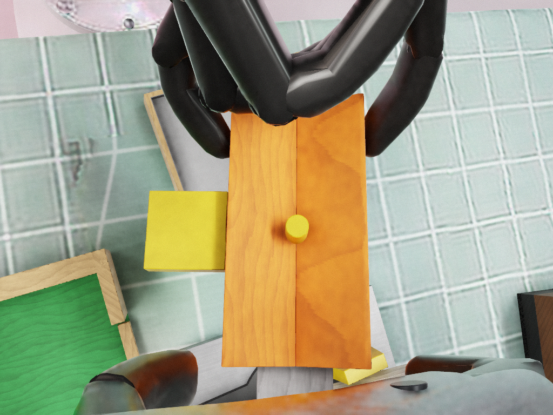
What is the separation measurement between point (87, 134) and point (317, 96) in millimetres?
274

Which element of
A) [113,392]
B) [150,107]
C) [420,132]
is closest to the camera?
[113,392]

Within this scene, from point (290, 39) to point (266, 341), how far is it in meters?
0.282

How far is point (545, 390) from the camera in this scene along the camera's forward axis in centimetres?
8.3

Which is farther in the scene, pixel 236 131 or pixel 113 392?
pixel 236 131

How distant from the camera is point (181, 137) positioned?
1.219 feet

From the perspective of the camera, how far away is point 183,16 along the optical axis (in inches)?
6.44

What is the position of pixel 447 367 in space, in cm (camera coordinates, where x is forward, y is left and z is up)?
(15.5, -5.0, -4.7)

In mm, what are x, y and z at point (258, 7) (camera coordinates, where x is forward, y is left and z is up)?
(127, 4, 48)

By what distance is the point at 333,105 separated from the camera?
0.455ft

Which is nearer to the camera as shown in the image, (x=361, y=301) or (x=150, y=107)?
(x=361, y=301)

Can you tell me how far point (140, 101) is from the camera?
379 millimetres

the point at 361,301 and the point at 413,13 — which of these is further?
the point at 361,301

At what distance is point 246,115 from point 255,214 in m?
0.041

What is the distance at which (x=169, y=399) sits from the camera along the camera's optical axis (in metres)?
0.151

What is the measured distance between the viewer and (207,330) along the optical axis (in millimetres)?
374

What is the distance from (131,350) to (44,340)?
0.057m

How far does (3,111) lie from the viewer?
0.356 meters

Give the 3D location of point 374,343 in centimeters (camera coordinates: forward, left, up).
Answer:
(39.3, -7.3, -10.2)

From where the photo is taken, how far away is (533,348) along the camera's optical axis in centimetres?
42.4

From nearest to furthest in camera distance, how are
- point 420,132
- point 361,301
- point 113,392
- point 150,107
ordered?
point 113,392 < point 361,301 < point 150,107 < point 420,132

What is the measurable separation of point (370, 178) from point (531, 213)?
150 mm

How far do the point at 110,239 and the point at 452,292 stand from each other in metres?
0.267
